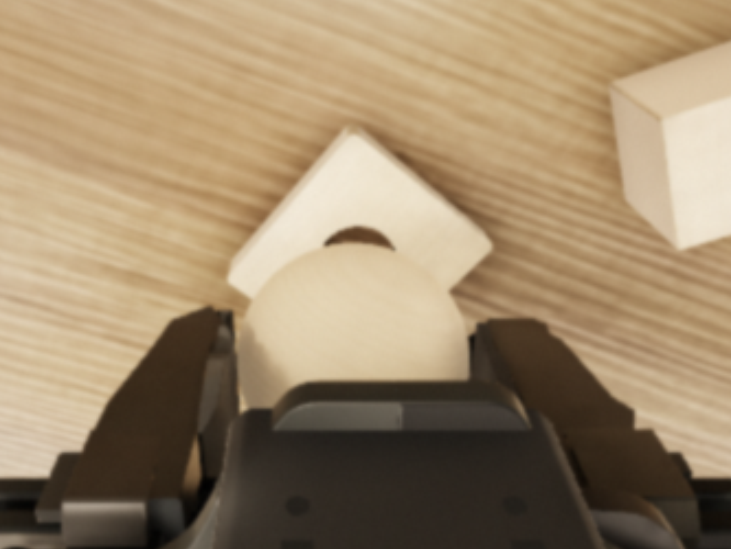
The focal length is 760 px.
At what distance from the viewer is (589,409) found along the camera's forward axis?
4.21 inches

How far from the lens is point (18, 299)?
0.617ft

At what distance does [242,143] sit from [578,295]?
0.302ft

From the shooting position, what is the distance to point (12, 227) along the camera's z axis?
17.9cm

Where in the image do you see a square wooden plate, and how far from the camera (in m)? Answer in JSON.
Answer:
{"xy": [407, 216], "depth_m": 0.175}

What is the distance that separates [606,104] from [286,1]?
0.07 meters

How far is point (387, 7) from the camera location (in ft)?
0.54

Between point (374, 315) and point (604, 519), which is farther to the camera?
point (374, 315)

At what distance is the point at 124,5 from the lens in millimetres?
159

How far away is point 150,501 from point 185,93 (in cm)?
10.5

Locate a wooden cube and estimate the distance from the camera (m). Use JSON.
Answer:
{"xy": [692, 137], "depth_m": 0.149}

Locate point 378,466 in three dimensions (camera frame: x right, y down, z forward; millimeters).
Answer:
(1, 15, 61)

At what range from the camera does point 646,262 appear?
194 mm

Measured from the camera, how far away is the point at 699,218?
0.16 metres

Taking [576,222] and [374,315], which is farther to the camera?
[576,222]

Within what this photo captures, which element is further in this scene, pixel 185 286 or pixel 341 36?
pixel 185 286

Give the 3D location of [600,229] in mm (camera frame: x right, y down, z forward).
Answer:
(56, -11, 189)

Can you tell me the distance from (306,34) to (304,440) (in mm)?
120

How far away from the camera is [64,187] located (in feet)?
0.58
